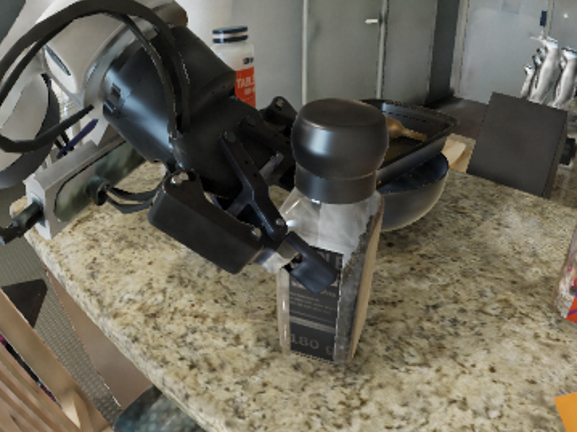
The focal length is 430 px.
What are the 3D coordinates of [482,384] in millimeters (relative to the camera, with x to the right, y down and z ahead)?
(142, 128, 278)

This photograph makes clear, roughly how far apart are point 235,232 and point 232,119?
0.085 meters

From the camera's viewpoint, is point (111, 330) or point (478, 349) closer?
point (478, 349)

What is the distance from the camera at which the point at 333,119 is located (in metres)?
0.207

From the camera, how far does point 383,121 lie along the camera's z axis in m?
0.211

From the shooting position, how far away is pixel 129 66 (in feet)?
0.711

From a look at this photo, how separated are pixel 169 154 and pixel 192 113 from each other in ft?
0.084

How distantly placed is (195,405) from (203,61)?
23.6cm

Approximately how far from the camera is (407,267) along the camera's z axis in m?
0.412

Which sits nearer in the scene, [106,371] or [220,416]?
[220,416]

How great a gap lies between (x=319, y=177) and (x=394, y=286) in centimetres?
20.8

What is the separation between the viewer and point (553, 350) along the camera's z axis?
0.958 ft

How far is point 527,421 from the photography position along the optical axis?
0.792ft

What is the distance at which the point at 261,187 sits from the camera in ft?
0.756

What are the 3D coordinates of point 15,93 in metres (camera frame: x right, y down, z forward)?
(-0.184, -0.080, 0.238)

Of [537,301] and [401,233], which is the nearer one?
[537,301]

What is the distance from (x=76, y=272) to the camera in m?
0.458
